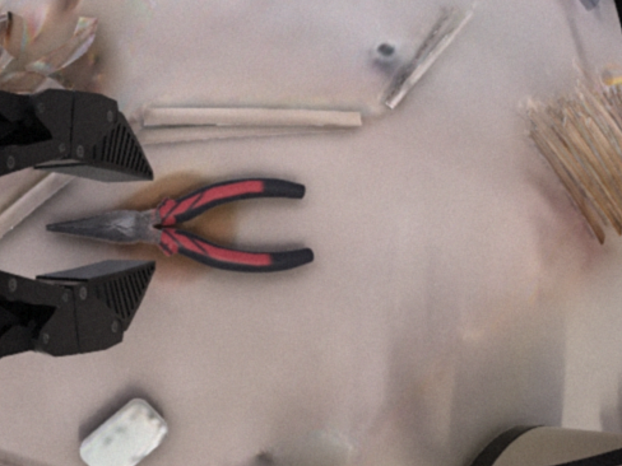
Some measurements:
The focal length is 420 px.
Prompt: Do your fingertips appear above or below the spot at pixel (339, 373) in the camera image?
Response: above

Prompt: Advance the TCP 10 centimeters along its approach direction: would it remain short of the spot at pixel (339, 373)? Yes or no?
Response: no

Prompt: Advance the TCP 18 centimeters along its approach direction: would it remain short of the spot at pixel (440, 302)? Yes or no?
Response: no

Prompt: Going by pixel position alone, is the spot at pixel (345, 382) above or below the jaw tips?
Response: below

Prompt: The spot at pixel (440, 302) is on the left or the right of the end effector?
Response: right

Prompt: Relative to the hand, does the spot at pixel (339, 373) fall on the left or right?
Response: right

